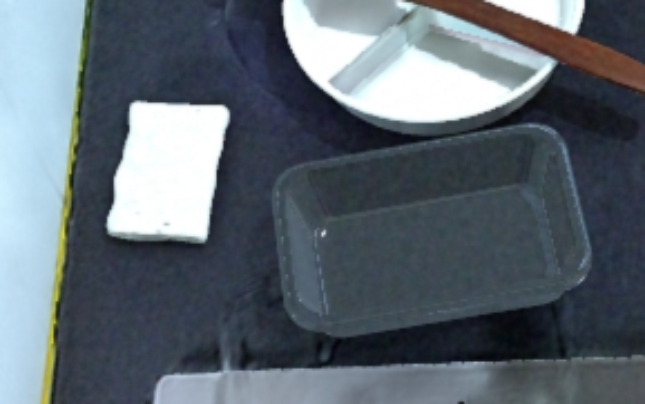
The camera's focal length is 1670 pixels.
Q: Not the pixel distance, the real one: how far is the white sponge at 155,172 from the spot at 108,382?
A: Roughly 14.0 cm in a straight line.
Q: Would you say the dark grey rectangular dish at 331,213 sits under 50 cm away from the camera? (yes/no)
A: No
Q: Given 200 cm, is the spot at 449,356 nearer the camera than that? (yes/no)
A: Yes
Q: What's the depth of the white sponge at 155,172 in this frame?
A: I'd say 107.2 cm.
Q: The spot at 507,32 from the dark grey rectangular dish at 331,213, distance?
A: Straight line: 15.8 cm.
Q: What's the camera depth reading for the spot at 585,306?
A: That's 100.2 cm.
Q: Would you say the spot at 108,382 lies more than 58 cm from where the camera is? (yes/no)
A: Yes
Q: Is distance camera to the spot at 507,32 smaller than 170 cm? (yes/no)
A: Yes
